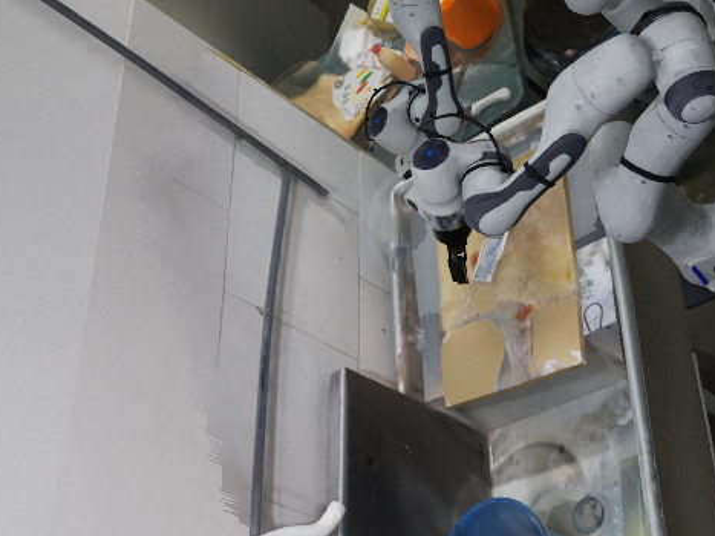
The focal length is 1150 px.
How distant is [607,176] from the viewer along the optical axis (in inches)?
82.21

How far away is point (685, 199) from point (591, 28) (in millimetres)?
1528

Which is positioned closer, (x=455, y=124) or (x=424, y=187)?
(x=424, y=187)

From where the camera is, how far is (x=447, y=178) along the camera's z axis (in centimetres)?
200.0

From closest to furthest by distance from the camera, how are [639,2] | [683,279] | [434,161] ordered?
[434,161] → [683,279] → [639,2]

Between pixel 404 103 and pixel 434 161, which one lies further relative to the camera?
pixel 404 103

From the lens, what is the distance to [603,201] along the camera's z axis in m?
2.078

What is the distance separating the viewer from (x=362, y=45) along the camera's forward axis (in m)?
3.595

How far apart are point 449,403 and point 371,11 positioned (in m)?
1.496

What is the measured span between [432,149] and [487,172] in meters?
0.105

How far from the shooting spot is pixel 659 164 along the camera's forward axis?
200.4 cm

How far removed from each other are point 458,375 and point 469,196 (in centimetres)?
82.0

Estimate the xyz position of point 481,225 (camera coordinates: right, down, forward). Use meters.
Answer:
(0.214, -0.073, 1.967)

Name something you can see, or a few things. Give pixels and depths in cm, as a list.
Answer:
- white bag [349,34]: 365.3 cm
- cleaver [490,264]: 274.2 cm

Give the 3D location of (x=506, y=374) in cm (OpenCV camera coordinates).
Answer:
(33.8, 24.2, 259.6)

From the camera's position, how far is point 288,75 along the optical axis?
12.678 feet

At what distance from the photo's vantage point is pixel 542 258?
2.652m

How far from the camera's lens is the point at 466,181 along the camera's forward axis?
2001 millimetres
